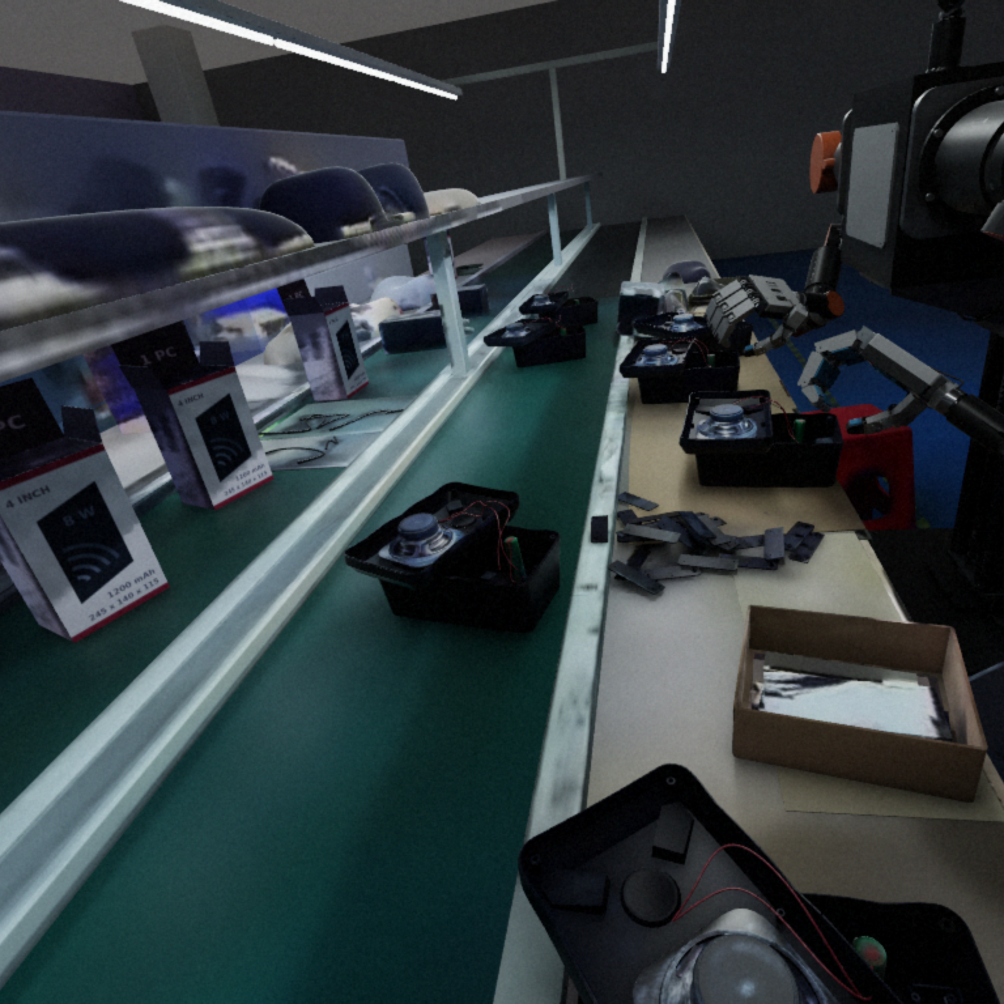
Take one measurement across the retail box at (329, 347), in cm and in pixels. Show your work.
Actual size ≈ 31.5 cm
Opposite edges: (312, 296), (347, 398)
Size in the image = √((347 − 312)² + (398 − 296)²) = 108 px
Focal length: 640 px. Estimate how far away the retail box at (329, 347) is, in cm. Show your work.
Depth = focal length × actual size / size in the image = 640 × 31.5 / 108 = 186.7 cm
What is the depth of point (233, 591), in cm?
100.5
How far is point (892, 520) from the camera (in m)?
2.061
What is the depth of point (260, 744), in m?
0.753
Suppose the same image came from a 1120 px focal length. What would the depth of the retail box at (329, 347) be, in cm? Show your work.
Depth = focal length × actual size / size in the image = 1120 × 31.5 / 108 = 326.7 cm
